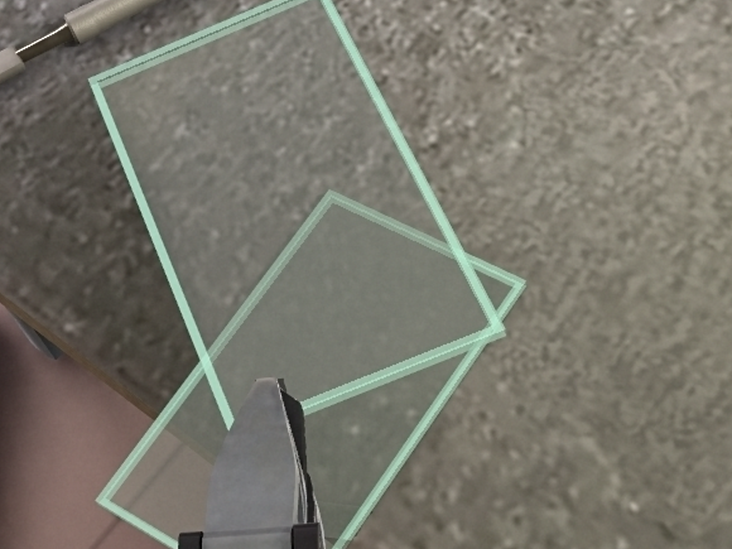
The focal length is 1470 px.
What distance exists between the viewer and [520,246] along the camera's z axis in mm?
559

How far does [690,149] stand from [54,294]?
9.89 inches

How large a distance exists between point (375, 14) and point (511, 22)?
0.057 m

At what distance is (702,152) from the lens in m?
0.569

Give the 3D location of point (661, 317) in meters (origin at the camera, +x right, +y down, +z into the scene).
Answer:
(0.106, 0.016, 0.537)

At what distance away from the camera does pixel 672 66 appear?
59.0cm

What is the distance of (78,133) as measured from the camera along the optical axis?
61.2 cm

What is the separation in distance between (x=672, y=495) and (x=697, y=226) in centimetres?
10.6

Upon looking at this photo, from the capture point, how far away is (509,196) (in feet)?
1.871

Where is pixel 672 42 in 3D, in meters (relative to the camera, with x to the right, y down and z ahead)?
(0.120, -0.091, 0.595)

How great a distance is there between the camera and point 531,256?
21.89 inches

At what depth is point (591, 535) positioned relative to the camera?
1.643 feet

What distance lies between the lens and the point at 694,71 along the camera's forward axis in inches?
23.11
